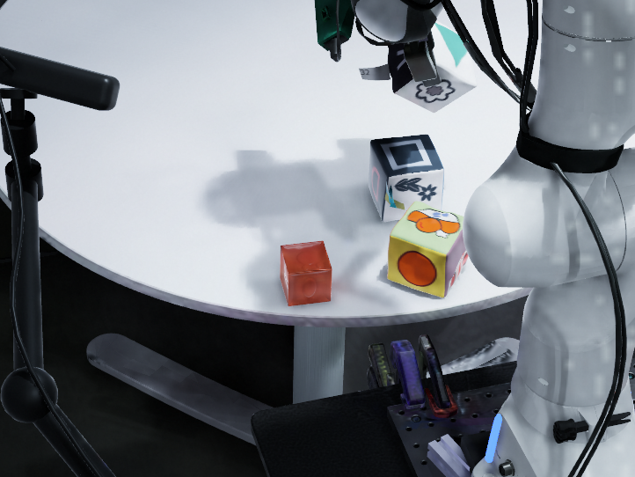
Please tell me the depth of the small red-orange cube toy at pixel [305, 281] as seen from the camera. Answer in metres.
Maybe 2.16m.
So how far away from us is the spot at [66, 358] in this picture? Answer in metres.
I'd estimate 3.16m.
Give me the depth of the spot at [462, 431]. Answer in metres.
Maybe 1.95m.
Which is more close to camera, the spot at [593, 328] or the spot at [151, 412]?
It looks like the spot at [593, 328] is nearer.
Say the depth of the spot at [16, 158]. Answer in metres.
It's 1.50m away.
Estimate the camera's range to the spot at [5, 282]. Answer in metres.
3.32m or so.
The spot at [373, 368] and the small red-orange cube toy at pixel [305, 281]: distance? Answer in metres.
My estimate is 0.14m.
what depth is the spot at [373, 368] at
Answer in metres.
2.12m.
